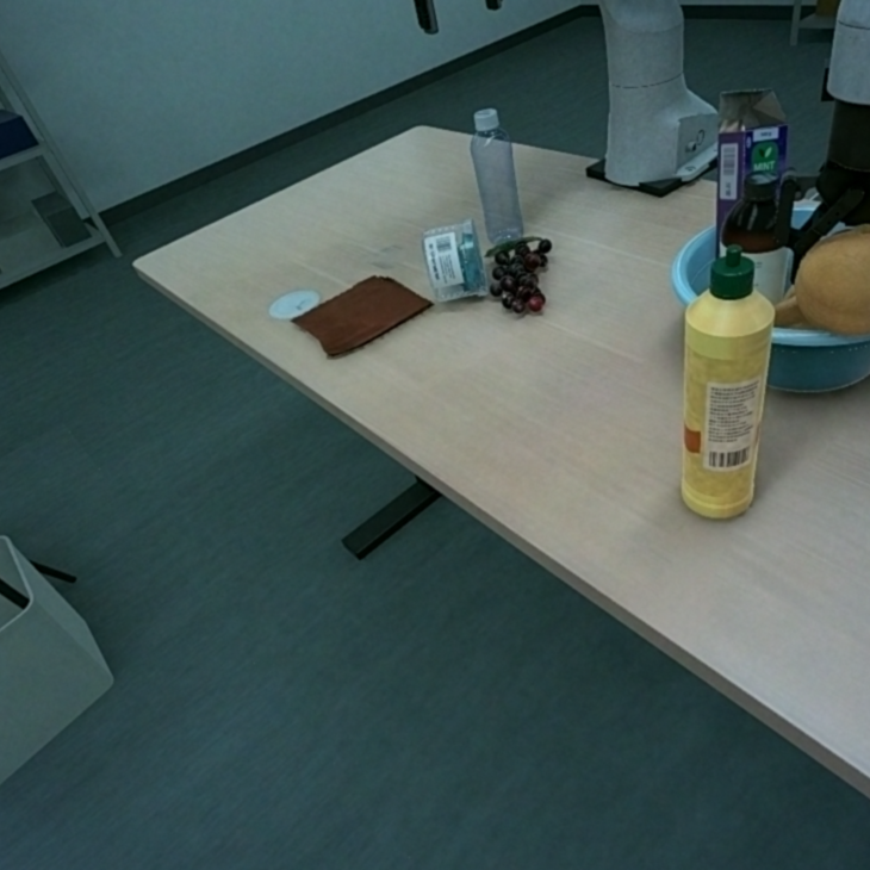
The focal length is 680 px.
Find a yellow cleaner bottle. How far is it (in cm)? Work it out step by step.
Position in the image: (738, 395)
Edge pixels: (684, 402), (762, 404)
Size in the image = sqrt((762 - 684)^2 + (404 - 402)^2) = 78 px
Physical size: about 5.7 cm
Distance = focal length * physical size / size in the image = 680 * 5.7 / 78 = 49.7 cm
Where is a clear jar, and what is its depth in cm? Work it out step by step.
Position in the image: (441, 263)
Edge pixels: (439, 227), (454, 299)
Size in the image = sqrt((454 - 439)^2 + (299 - 227)^2) = 74 px
Physical size: about 9.2 cm
Distance = focal length * physical size / size in the image = 680 * 9.2 / 74 = 84.5 cm
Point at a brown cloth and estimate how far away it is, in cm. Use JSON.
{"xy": [354, 325], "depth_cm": 91.9}
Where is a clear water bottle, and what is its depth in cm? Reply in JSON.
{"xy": [484, 150], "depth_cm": 93.0}
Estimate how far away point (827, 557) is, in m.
0.542
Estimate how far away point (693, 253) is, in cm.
73.9
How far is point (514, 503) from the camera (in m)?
0.643
